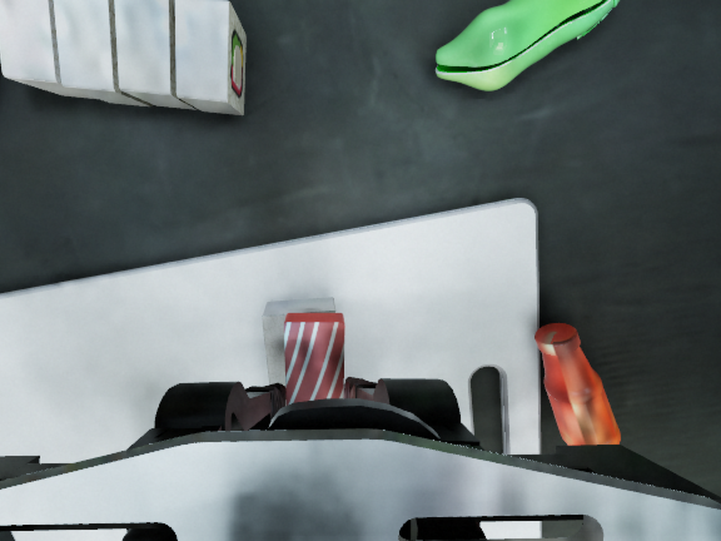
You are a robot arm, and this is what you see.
### Estimate depth: the red striped block located at [318, 341].
It's roughly 0.15 meters from the lens.

### With point [209, 234] as zero, what's the depth of point [631, 370]?
I'd say 0.06 meters.

### Find the distance between point [247, 208] and the camera.
It's 0.19 meters away.

### For this image, determine the depth of point [163, 154].
About 0.18 meters.

### point [471, 385] further than 0.1 meters from cam
Write 1 for yes and 0 for no.
1

### What's the distance from my viewpoint to point [612, 402]?
Depth: 0.26 meters.

